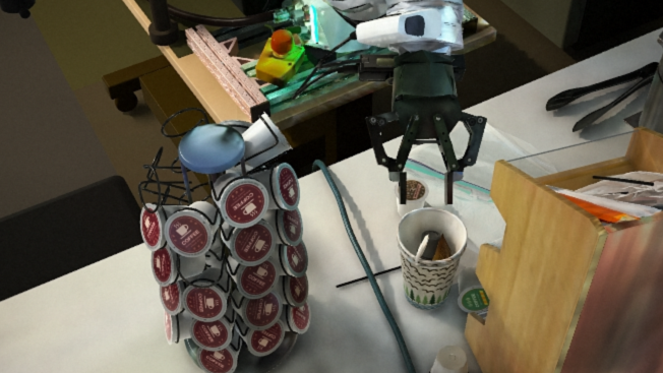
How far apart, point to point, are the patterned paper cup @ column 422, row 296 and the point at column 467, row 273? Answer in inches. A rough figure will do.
It's about 3 inches.
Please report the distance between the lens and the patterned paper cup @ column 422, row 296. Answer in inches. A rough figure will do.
Depth: 42 inches.
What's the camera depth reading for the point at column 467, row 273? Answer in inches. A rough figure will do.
Estimated at 43 inches.
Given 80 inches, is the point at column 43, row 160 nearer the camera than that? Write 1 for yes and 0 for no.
0
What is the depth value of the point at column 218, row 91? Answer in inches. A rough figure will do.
I'd say 63 inches.
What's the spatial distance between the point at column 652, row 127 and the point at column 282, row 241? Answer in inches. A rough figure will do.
About 19 inches apart.
